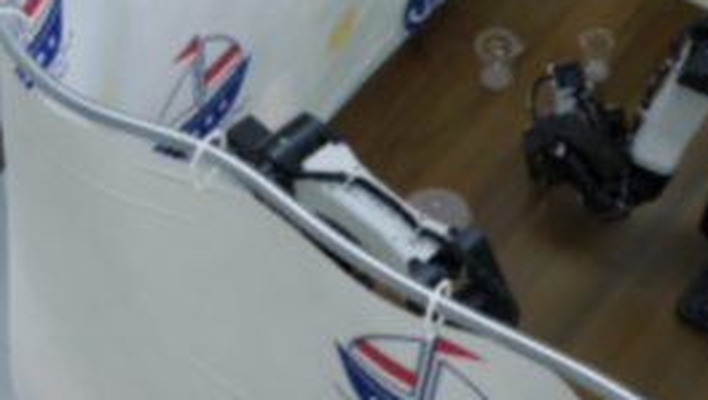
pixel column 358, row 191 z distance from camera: 2.6 m
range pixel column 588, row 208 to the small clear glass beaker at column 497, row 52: 0.3 m
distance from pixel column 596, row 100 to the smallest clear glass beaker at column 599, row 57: 0.2 m
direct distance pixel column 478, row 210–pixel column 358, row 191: 0.6 m
